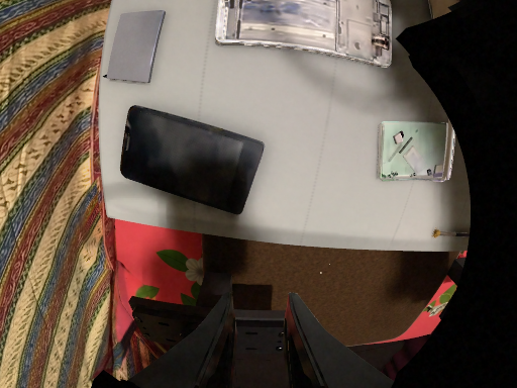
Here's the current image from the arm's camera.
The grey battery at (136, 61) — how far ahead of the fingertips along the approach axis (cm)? 8.8
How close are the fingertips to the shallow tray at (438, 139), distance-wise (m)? 0.203
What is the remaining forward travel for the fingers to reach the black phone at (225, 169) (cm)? 8.1
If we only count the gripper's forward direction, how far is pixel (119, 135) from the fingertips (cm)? 9.4
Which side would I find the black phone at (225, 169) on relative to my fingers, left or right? left
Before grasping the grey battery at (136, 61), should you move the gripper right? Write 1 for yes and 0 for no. 0
